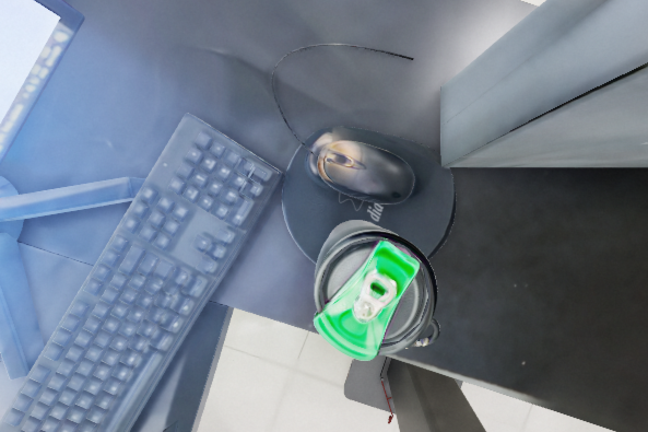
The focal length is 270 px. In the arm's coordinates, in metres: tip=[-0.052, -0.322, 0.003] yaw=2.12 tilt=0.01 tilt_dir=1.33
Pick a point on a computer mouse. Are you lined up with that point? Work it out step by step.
Computer mouse: at (369, 178)
Spot straight below the gripper: (354, 343)
Error right in the image ≈ 0.021 m
Error up in the image ≈ 0.099 m
Image right, in the arm's axes = (cos(yaw), sin(yaw)) = (cos(2.12), sin(2.12)) = (-0.522, 0.853)
Image up, in the arm's axes = (-sin(yaw), cos(yaw)) = (-0.853, -0.522)
Move = error right * image right + error up * image up = 0.021 * (-0.522, 0.853) + 0.099 * (-0.853, -0.522) = (-0.095, -0.034) m
New position = tip + move = (-0.052, -0.322) + (-0.095, -0.034) = (-0.147, -0.356) m
Length of the move = sqrt((-0.095)^2 + (-0.034)^2) = 0.101 m
Lined up (within 0.02 m)? 0.101 >= 0.02, so no
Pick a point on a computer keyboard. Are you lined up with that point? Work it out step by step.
Computer keyboard: at (114, 345)
Spot straight below the gripper: (354, 343)
Error right in the image ≈ -0.262 m
Error up in the image ≈ -0.083 m
Image right, in the arm's axes = (cos(yaw), sin(yaw)) = (cos(2.12), sin(2.12)) = (-0.522, 0.853)
Image up, in the arm's axes = (-sin(yaw), cos(yaw)) = (-0.853, -0.522)
Move = error right * image right + error up * image up = -0.262 * (-0.522, 0.853) + (-0.083) * (-0.853, -0.522) = (0.208, -0.180) m
New position = tip + move = (-0.052, -0.322) + (0.208, -0.180) = (0.156, -0.502) m
Length of the move = sqrt(0.208^2 + (-0.180)^2) = 0.275 m
Lined up (within 0.02 m)? 0.275 >= 0.02, so no
